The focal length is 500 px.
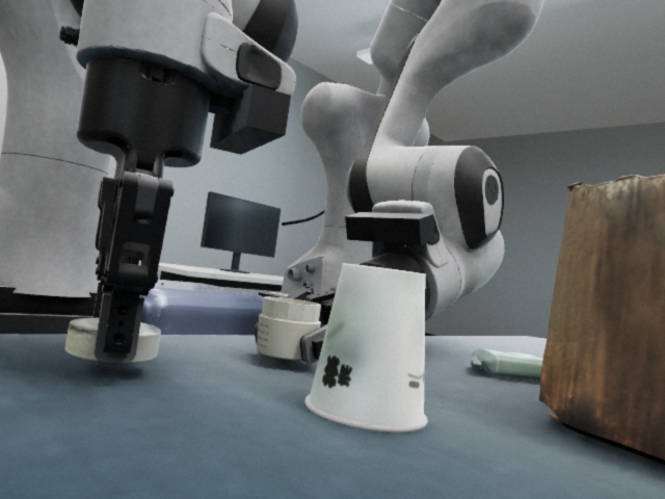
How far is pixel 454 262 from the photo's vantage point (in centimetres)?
53.4

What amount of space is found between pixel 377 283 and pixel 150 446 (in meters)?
0.143

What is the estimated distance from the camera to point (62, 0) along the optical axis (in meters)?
0.501

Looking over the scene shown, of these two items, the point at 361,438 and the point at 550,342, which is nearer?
the point at 361,438

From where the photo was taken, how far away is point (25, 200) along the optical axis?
19.67 inches

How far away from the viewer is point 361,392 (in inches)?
10.86

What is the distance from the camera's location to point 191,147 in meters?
0.300

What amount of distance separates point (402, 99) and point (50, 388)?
0.504 metres

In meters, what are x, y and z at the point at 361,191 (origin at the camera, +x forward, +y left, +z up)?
(0.601, -0.034, 0.068)

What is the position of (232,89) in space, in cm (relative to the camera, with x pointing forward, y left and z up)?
(32.2, 6.5, 10.3)

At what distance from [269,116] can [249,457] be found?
192 millimetres

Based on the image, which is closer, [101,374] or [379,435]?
[379,435]

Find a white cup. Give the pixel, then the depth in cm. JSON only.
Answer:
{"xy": [377, 303], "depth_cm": 28.3}

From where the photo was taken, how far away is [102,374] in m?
0.301

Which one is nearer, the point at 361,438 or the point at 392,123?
the point at 361,438

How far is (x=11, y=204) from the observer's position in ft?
1.636

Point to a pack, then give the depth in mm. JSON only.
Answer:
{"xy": [490, 364], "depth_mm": 497}

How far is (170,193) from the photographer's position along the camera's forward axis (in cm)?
25.6

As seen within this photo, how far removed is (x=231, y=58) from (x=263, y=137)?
0.167 feet
